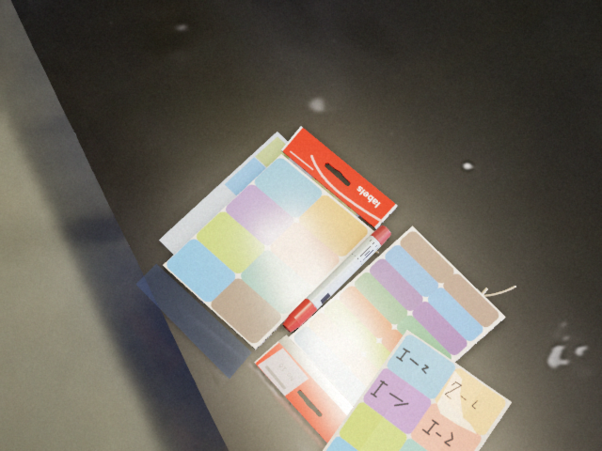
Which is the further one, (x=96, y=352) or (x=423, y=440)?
(x=96, y=352)

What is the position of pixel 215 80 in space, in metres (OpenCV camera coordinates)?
(-0.094, -0.160, 1.347)

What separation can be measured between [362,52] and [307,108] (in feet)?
0.30

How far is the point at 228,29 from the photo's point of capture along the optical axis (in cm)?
136.7

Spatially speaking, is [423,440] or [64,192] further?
[64,192]

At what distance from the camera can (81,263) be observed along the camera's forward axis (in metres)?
2.08

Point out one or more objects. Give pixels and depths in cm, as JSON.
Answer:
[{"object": "striped label pack", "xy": [380, 295], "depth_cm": 125.3}, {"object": "label sheet", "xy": [221, 198], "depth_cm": 129.8}, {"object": "coloured label pack", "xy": [300, 248], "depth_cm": 127.1}]

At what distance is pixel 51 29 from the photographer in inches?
54.16

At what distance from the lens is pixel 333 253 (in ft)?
4.16

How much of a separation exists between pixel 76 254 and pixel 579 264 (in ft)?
3.50

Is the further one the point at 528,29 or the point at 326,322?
the point at 528,29

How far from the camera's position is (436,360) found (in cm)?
122.7

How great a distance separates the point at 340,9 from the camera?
1.37 metres

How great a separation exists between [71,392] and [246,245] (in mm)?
842

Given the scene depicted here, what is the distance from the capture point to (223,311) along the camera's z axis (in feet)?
4.11

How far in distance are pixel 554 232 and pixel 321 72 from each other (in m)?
0.31

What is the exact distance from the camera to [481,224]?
4.197ft

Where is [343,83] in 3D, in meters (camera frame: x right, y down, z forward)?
(0.047, -0.156, 1.340)
